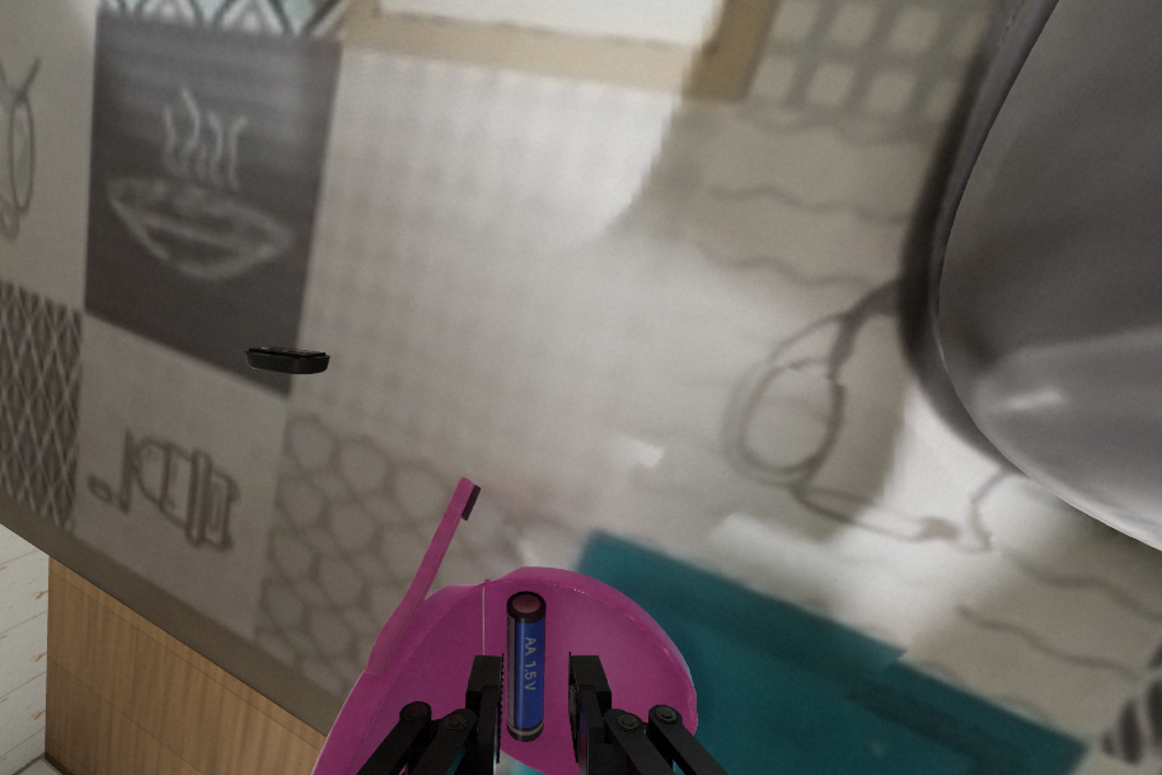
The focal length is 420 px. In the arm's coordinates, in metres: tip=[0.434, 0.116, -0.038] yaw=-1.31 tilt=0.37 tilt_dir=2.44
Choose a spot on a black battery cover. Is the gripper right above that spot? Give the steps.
Black battery cover: at (310, 363)
Where the gripper would land: (553, 623)
Error right in the picture ≈ -0.089 m
Error up in the picture ≈ 0.091 m
Picture right, in the arm's axes = (cos(yaw), sin(yaw)) = (cos(-1.31), sin(-1.31)) = (0.258, -0.966)
Picture up, in the arm's axes = (-sin(yaw), cos(yaw)) = (0.966, 0.258)
Move = error right × picture right + error up × picture up = -0.089 × (0.258, -0.966) + 0.091 × (0.966, 0.258) = (0.065, 0.109) m
New position = tip + move = (0.434, 0.116) + (0.065, 0.109) = (0.499, 0.225) m
Distance to move = √(0.065² + 0.109²) = 0.127 m
Lined up (within 0.02 m)? 0.127 ≥ 0.02, so no
